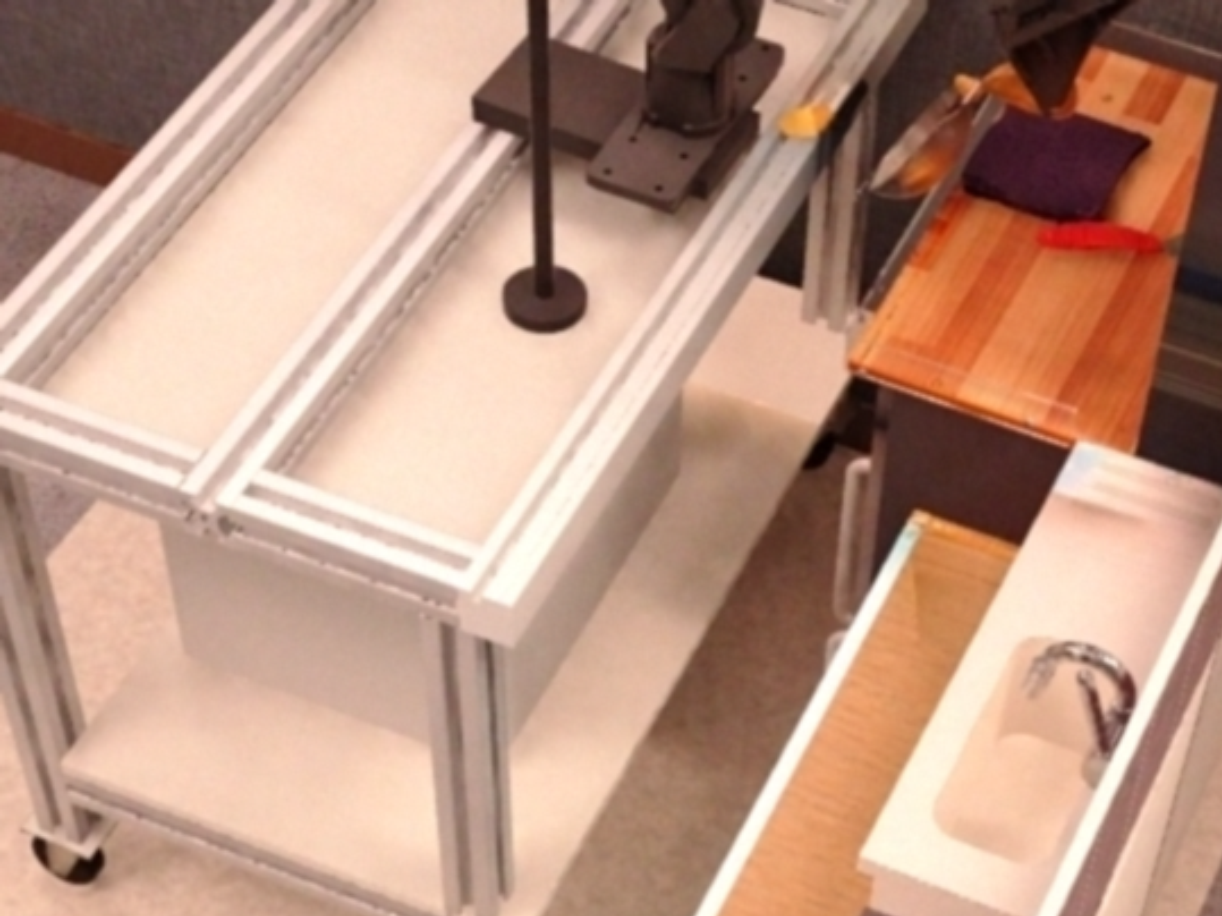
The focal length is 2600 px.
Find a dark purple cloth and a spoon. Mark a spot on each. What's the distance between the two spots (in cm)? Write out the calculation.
Dark purple cloth: at (1025, 164), depth ~ 186.5 cm
Spoon: at (1107, 232), depth ~ 181.8 cm
Difference in the image plane ~ 7.7 cm
Depth difference = 186.5 - 181.8 = 4.7 cm
Distance = sqrt(difference in the image plane**2 + depth difference**2) = sqrt(7.7**2 + 4.7**2) = 9.0 cm
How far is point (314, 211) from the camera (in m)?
1.89
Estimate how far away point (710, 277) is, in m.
1.80
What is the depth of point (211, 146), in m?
1.88
